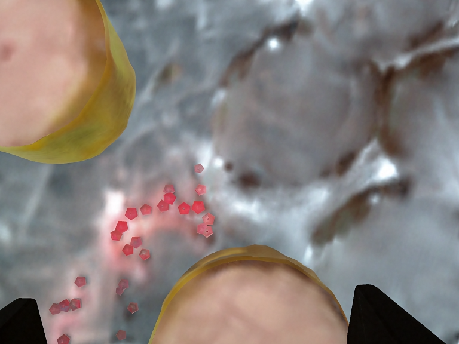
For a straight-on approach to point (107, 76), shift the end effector 17 millimetres left and 34 millimetres up.
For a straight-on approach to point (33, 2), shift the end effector 31 millimetres left and 46 millimetres up.
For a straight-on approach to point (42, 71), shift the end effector 29 millimetres left and 35 millimetres up.
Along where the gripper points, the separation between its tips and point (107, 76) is 27 millimetres.
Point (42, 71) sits 92 millimetres from the camera.
